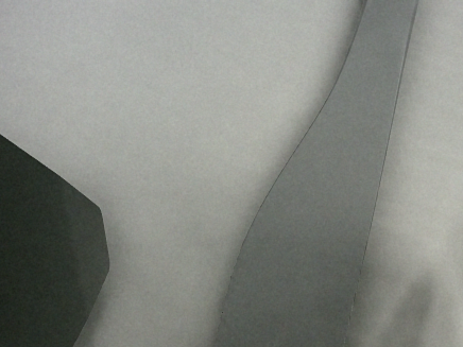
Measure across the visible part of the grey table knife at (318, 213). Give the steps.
Physical span ≈ 2.1 cm
Opposite edges: (263, 201), (371, 226)
Span in the image = √((371 - 263)² + (226 - 201)²) = 111 px
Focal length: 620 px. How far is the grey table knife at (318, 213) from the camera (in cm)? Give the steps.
Distance = focal length · physical span / span in the image = 620 · 2.1 / 111 = 11.7 cm
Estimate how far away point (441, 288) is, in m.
0.115
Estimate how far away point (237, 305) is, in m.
0.110
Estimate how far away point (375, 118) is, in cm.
12.4
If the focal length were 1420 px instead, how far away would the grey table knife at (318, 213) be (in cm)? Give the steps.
Distance = focal length · physical span / span in the image = 1420 · 2.1 / 111 = 26.9 cm
